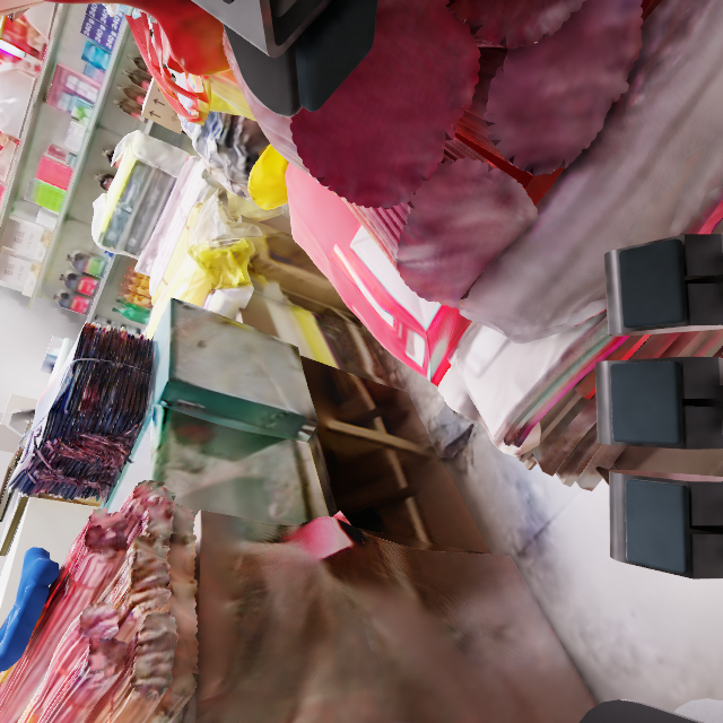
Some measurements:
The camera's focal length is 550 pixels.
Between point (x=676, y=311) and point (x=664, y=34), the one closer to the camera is point (x=676, y=311).
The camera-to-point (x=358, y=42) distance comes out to 10.7cm.
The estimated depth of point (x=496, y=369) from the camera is 28.7cm.
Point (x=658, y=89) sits 23.6cm from the camera.
